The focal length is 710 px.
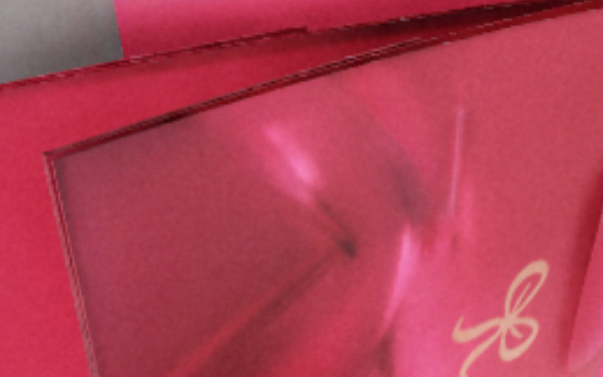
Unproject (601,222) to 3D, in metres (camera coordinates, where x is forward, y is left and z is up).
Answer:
(0.161, -0.071, -0.008)

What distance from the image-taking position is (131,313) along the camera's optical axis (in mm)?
92

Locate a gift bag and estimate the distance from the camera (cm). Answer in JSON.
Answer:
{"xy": [296, 366], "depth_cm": 11.8}

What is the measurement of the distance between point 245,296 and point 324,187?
0.067 feet

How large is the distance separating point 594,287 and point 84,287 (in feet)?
0.430

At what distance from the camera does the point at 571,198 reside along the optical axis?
0.517ft

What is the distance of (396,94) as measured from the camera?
0.375ft

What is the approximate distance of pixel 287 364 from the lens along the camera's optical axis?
0.382 feet

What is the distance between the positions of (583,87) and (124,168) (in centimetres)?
10.1

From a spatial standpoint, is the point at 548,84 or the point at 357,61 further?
the point at 548,84

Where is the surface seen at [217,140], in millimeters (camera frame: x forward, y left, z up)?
(94, 11, 6)

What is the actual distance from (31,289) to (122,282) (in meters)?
0.044

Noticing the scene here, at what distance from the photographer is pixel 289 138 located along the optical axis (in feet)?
0.336

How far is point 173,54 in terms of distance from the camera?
12.4cm

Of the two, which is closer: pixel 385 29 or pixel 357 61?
pixel 357 61

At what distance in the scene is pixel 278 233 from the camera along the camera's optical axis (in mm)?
106

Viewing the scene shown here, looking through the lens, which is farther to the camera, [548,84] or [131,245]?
[548,84]

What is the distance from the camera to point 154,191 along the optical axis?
0.293 feet
